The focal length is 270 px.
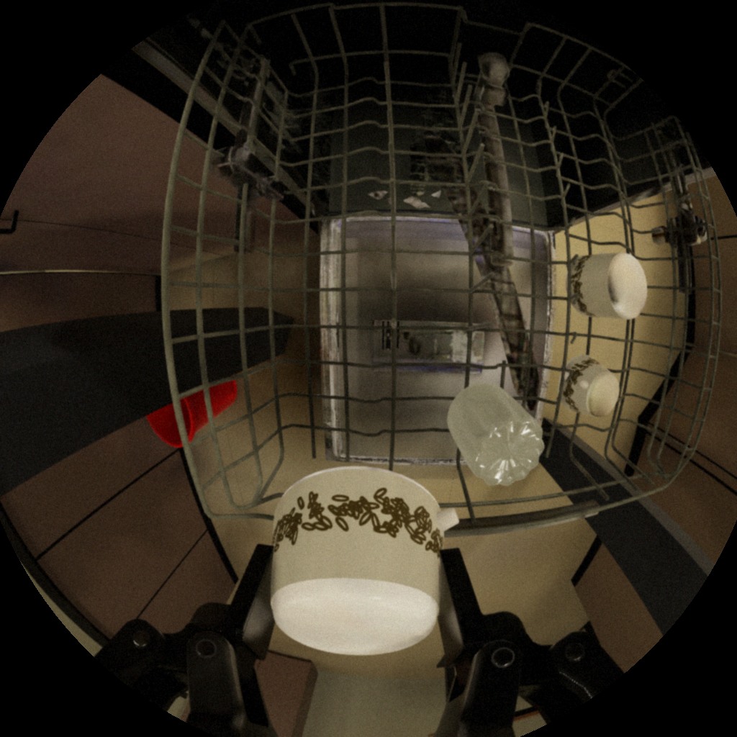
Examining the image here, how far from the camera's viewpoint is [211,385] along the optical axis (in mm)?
181

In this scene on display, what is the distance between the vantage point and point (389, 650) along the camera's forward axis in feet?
0.18

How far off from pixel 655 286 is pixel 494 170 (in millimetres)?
248

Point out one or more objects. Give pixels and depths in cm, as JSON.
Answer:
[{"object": "small floral cup", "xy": [323, 530], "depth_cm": 6.7}, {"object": "clear drinking glass", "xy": [483, 414], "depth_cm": 20.0}]

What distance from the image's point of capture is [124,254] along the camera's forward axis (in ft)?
1.56

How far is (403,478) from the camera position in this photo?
0.09 meters

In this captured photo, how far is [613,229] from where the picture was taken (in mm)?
593

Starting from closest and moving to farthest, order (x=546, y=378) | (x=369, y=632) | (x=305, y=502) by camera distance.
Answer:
(x=369, y=632) < (x=305, y=502) < (x=546, y=378)

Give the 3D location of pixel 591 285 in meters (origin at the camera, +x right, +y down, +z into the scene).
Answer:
(0.203, -0.076, 0.185)

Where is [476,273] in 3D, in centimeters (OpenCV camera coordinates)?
(23.4, -20.6, 54.1)

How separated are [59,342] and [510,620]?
388 millimetres

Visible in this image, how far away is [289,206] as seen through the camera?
19.95 inches

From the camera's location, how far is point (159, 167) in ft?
0.73

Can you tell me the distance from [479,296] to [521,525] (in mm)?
478

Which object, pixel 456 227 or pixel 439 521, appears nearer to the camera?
pixel 439 521

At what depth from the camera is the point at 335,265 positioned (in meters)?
0.55

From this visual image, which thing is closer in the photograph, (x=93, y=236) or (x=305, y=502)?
(x=305, y=502)

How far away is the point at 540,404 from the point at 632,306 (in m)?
0.47
